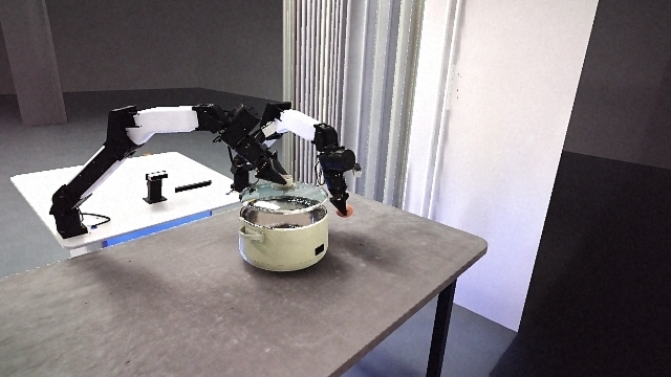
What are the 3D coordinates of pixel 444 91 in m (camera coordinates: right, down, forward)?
(0.548, -0.490, 1.959)

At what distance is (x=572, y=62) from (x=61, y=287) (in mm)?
1885

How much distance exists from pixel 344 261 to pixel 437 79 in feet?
4.074

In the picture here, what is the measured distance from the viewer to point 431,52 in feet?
6.427

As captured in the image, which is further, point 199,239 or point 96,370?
point 199,239

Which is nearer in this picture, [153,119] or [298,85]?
[153,119]

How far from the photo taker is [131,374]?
68.3cm

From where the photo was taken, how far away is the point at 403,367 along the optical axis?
172.2 cm

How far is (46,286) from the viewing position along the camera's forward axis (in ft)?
3.002

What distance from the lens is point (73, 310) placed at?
32.99 inches

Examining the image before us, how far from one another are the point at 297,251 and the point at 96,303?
46.0 cm

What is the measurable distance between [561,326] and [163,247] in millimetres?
1999

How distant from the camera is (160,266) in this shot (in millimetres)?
1019

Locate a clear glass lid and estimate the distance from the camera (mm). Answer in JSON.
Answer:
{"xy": [268, 201], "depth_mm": 964}

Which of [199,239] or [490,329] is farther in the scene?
[490,329]

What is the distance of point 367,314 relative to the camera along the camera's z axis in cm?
86.9

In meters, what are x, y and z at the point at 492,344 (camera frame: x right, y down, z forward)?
(0.763, 0.758, 1.888)

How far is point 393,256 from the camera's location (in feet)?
3.701
